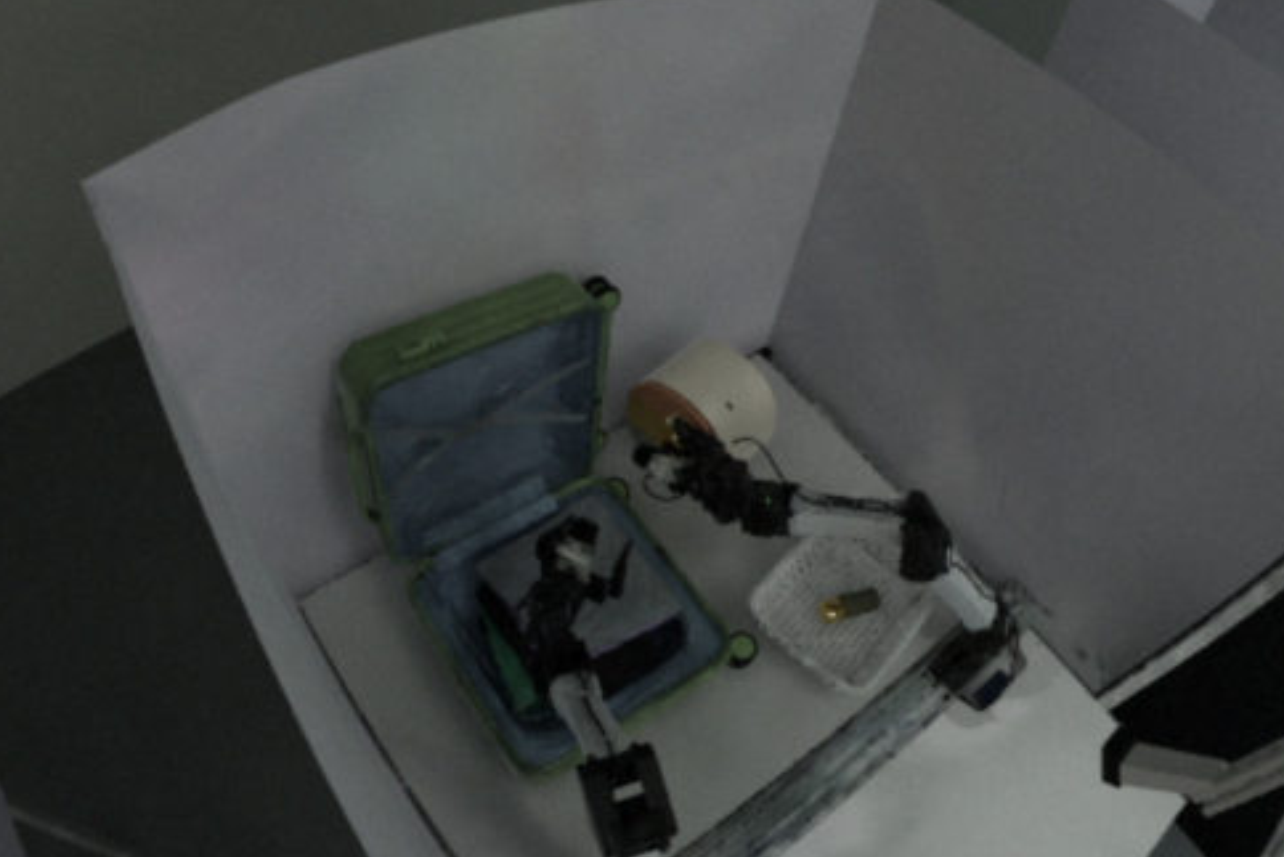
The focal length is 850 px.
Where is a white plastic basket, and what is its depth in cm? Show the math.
Location: (863, 555)
Opposite edges: (787, 554), (903, 649)
Span in the image = √((903 − 787)² + (649 − 554)²) = 150 px
Actual span ≈ 26.6 cm
Depth = focal length × actual span / span in the image = 850 × 26.6 / 150 = 150.7 cm
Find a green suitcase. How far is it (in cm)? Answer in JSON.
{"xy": [505, 455], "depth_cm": 149.2}
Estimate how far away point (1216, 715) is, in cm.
188.2
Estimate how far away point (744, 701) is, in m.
1.428
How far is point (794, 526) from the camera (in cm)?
129.1
